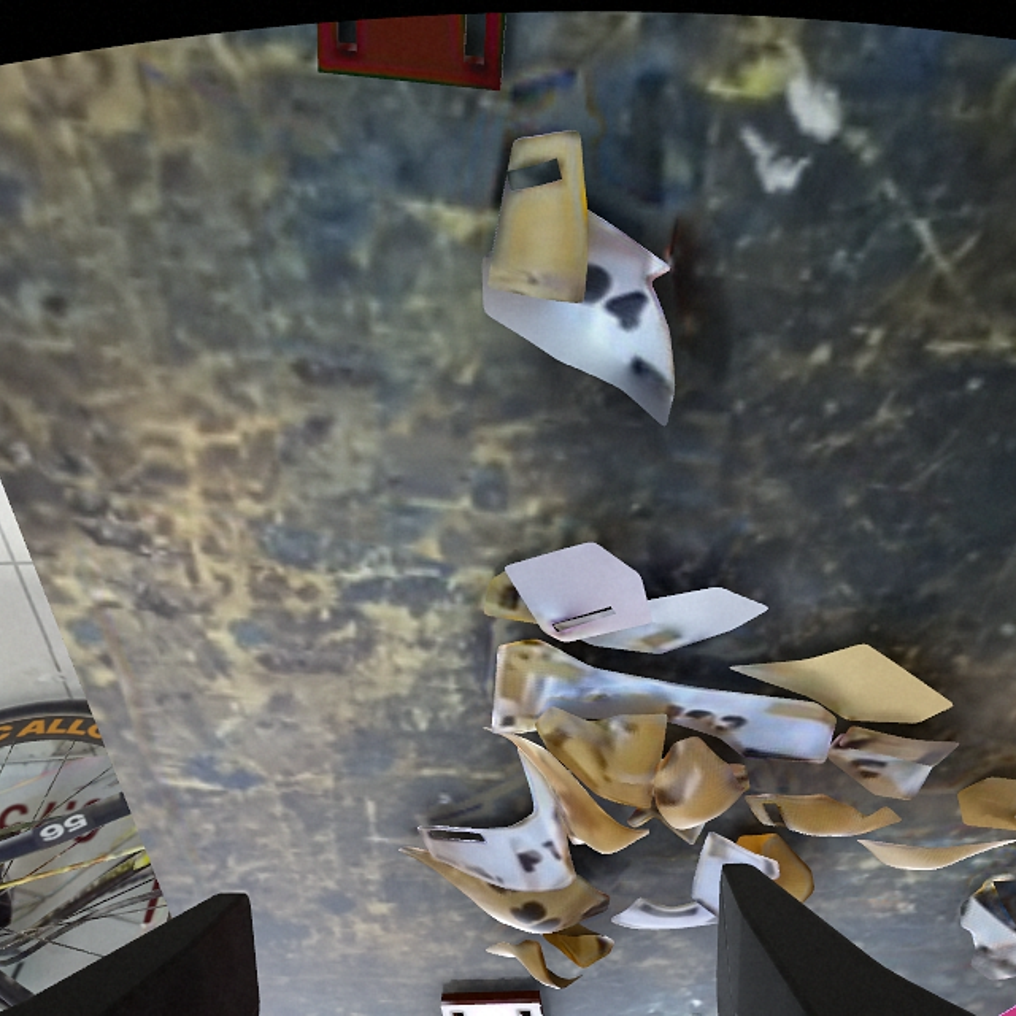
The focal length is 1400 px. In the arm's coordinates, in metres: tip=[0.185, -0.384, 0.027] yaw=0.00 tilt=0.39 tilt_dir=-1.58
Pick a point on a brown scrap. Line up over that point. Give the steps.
Brown scrap: at (594, 819)
Where the gripper would land: (534, 234)
Error right in the picture ~ 0.010 m
Error up in the picture ~ -0.149 m
Picture right, in the arm's axes = (cos(yaw), sin(yaw)) = (cos(0.00), sin(0.00)) = (1.000, 0.000)
Picture up, in the arm's axes = (-sin(yaw), cos(yaw)) = (0.000, 1.000)
Move = error right * picture right + error up * picture up = 0.010 * (1.000, 0.000) + (-0.149) * (0.000, 1.000) = (0.010, -0.149) m
Target = tip + move = (0.185, -0.384) + (0.010, -0.149) = (0.195, -0.533) m
Distance to move = sqrt(0.010**2 + (-0.149)**2) = 0.149 m
Lined up before moving (within 0.02 m)? 0.149 >= 0.02, so no
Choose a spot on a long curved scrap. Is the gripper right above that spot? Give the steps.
Long curved scrap: at (519, 694)
Where the gripper would land: (534, 234)
Error right in the picture ~ -0.006 m
Error up in the picture ~ -0.120 m
Picture right, in the arm's axes = (cos(yaw), sin(yaw)) = (cos(0.00), sin(0.00)) = (1.000, 0.000)
Picture up, in the arm's axes = (-sin(yaw), cos(yaw)) = (0.000, 1.000)
Move = error right * picture right + error up * picture up = -0.006 * (1.000, 0.000) + (-0.120) * (0.000, 1.000) = (-0.006, -0.120) m
Target = tip + move = (0.185, -0.384) + (-0.006, -0.120) = (0.179, -0.504) m
Distance to move = sqrt((-0.006)**2 + (-0.120)**2) = 0.120 m
Lined up (within 0.02 m)? 0.120 >= 0.02, so no
